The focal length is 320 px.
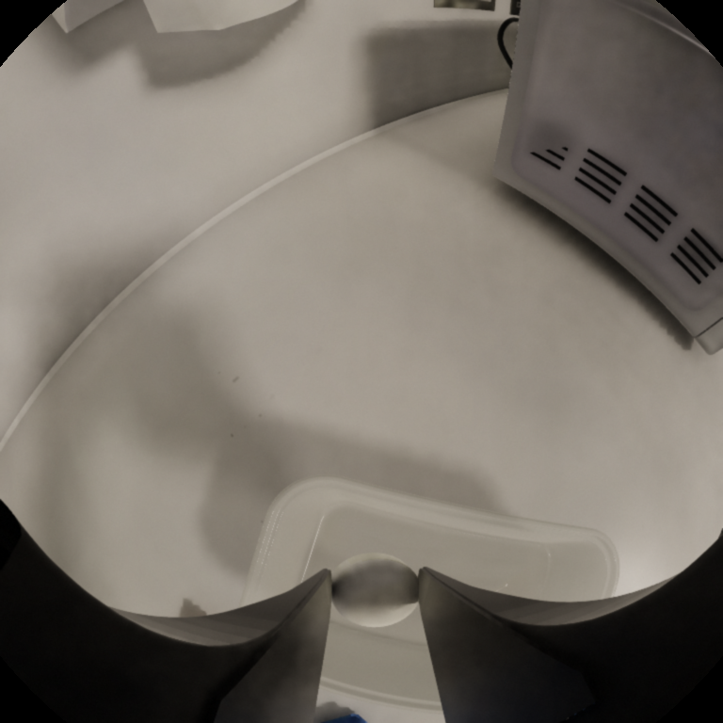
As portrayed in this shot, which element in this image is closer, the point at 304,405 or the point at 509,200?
the point at 304,405

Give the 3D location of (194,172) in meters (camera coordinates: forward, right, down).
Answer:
(0.238, -0.158, -0.178)

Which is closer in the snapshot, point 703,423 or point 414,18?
point 703,423

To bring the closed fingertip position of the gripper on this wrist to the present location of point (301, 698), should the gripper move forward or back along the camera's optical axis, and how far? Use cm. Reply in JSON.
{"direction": "back", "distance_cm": 5.5}

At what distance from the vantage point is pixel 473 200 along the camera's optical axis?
0.273 m

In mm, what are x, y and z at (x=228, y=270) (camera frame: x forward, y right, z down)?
(262, -119, -81)

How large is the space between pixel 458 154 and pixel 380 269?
8.03 inches

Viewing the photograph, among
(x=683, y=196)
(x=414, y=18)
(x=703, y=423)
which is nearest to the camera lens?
(x=683, y=196)

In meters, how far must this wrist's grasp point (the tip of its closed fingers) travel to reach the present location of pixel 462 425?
0.120

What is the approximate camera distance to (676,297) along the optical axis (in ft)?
0.580

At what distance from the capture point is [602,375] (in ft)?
0.641

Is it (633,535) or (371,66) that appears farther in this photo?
(371,66)

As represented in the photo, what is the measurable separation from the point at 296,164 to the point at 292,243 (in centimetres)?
12.6

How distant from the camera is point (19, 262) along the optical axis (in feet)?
0.505

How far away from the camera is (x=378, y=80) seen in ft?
0.907

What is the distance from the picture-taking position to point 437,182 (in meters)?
0.288

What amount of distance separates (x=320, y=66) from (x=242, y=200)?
168 millimetres

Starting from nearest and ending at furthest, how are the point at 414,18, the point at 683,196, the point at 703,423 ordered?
the point at 683,196
the point at 703,423
the point at 414,18

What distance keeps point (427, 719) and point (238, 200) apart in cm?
48.2

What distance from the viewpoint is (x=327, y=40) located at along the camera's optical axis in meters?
0.202

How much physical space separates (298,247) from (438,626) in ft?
0.898

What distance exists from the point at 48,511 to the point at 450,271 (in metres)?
0.441

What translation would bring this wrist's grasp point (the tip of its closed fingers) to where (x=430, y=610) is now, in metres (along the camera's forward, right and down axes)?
(-0.022, 0.017, -0.002)

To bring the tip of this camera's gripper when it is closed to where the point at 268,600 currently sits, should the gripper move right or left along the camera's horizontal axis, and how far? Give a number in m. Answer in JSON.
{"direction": "left", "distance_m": 0.024}

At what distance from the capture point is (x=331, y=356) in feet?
0.723

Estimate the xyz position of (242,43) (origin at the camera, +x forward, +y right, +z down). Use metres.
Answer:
(0.164, -0.102, -0.271)

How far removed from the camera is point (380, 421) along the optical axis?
200 mm
